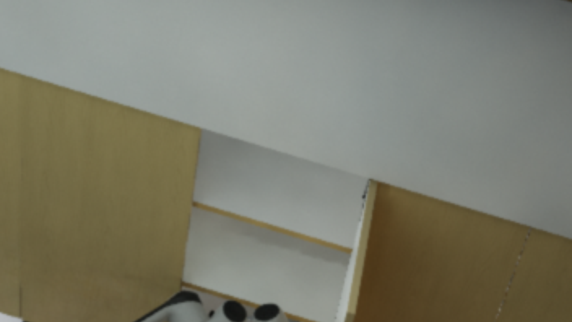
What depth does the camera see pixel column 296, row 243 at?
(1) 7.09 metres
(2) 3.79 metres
2
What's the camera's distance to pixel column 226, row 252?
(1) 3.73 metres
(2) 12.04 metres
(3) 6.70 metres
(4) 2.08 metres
1
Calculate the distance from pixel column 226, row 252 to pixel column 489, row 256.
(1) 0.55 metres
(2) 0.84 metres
2
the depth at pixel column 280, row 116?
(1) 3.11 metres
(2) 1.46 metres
1
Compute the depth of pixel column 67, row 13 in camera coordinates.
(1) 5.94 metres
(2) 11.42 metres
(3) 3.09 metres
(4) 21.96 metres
3
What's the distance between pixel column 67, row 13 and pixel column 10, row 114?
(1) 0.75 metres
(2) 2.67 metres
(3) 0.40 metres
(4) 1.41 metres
3
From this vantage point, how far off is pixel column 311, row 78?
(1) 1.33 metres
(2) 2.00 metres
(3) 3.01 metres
3
